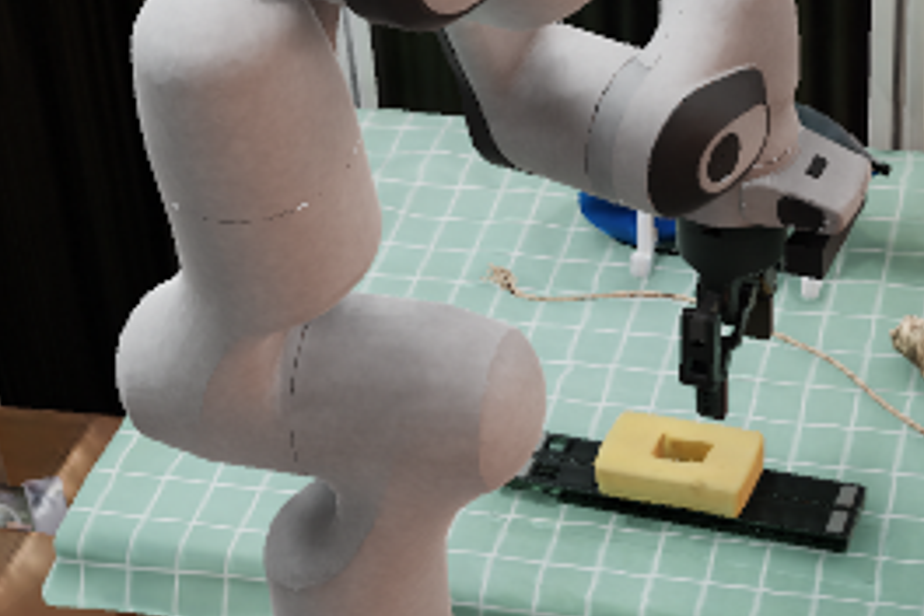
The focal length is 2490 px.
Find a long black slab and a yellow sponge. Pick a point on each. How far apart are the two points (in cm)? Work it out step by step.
Long black slab: at (810, 512), depth: about 177.8 cm
Yellow sponge: at (694, 456), depth: about 182.0 cm
Offset across the image: about 8.4 cm
Depth offset = 182.0 - 177.8 = 4.2 cm
Distance = sqrt(offset across the image^2 + depth offset^2) = sqrt(8.4^2 + 4.2^2) = 9.4 cm
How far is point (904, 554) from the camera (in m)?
1.76
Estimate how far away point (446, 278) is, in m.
2.09
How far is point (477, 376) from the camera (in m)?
1.36
